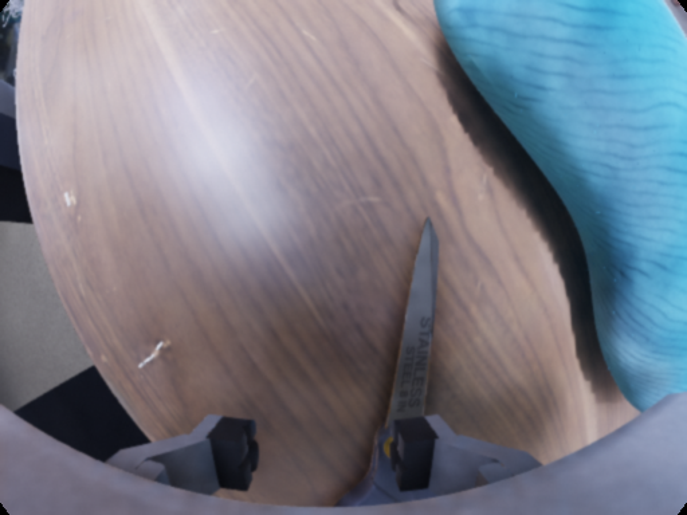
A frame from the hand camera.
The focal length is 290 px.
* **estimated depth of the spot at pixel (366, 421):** 4 inches
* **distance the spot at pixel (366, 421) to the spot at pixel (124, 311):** 5 inches
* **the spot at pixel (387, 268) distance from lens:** 4 inches
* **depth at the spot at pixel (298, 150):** 4 inches
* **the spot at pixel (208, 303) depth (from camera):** 4 inches
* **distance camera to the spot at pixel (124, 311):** 4 inches
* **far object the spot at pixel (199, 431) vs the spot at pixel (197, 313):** the spot at pixel (197, 313)
